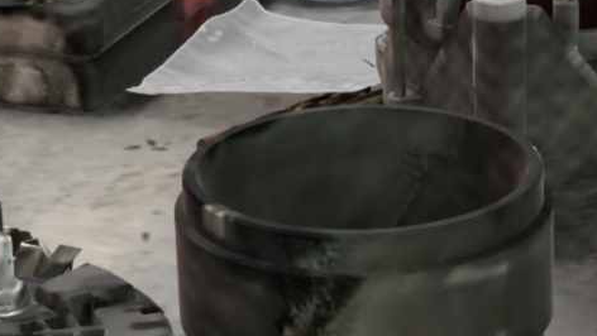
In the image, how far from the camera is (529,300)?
3.187ft

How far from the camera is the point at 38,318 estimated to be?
805 mm

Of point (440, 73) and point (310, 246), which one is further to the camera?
point (440, 73)

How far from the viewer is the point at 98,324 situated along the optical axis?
2.648 feet

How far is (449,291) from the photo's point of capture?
946 millimetres

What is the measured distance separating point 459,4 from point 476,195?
0.15m

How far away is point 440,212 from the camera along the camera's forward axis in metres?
1.04

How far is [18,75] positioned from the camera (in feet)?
4.57

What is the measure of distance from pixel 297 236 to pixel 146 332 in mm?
153

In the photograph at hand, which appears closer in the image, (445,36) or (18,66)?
(445,36)

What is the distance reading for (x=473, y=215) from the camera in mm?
948

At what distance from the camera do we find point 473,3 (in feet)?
3.68

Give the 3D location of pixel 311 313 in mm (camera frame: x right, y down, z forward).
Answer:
(4, 45, 946)

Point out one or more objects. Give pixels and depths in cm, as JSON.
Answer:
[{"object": "dark ring", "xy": [388, 243], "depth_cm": 93.8}, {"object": "clear plastic bag", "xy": [247, 33], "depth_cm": 146.9}]

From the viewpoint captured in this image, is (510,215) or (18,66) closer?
(510,215)

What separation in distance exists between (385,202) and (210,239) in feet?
0.33

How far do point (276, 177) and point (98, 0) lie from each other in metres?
0.37

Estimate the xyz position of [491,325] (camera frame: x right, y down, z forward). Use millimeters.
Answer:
(60, 49, 959)
